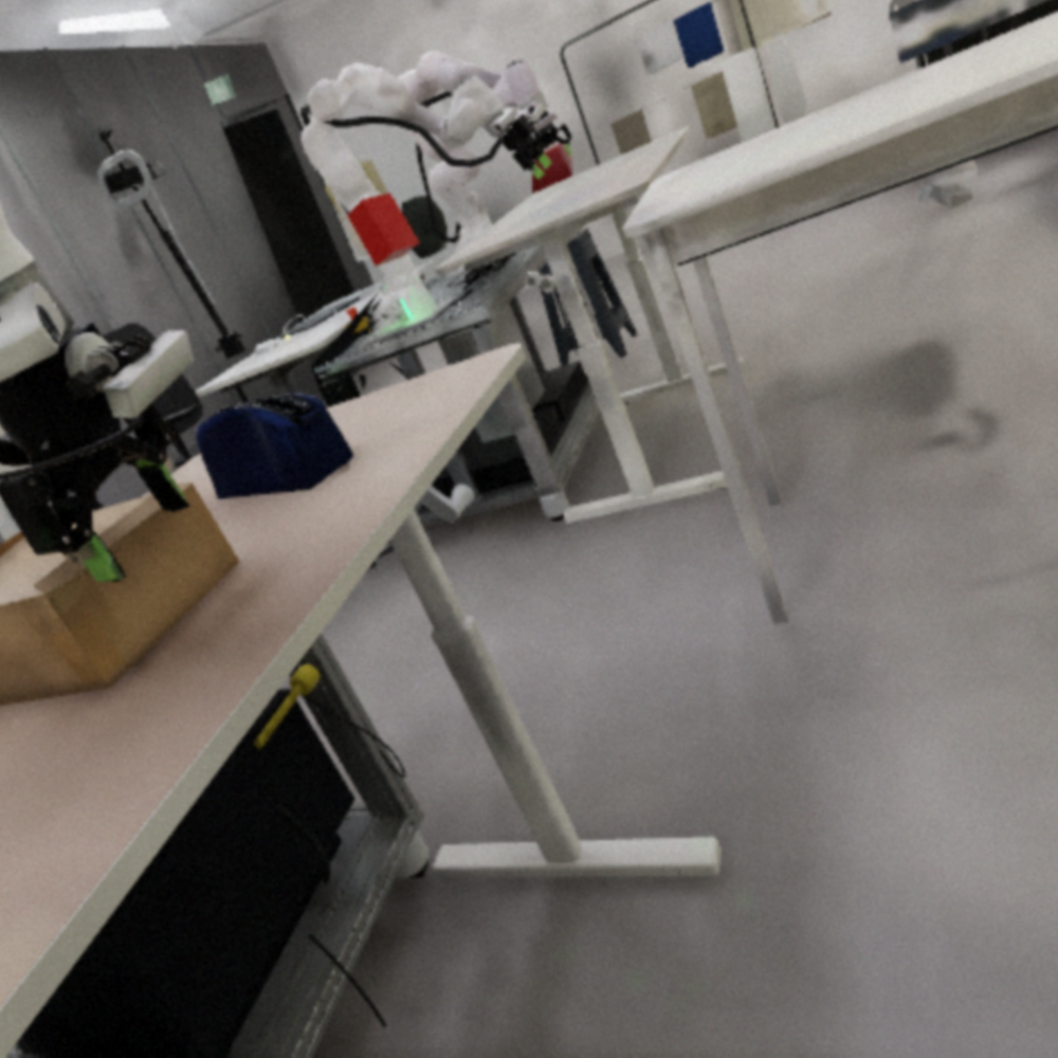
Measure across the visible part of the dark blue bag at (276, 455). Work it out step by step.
Physical span ≈ 10.7 cm
Opposite edges: (262, 398), (285, 491)
Span in the image = √((285 − 262)² + (491 − 398)²) = 96 px
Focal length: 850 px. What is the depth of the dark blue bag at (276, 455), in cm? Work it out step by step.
Depth = focal length × physical span ÷ span in the image = 850 × 10.7 ÷ 96 = 94.7 cm
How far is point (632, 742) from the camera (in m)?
1.684
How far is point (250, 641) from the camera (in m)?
0.623
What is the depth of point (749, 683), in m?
1.690
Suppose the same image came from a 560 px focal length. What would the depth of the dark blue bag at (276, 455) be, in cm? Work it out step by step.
Depth = focal length × physical span ÷ span in the image = 560 × 10.7 ÷ 96 = 62.4 cm
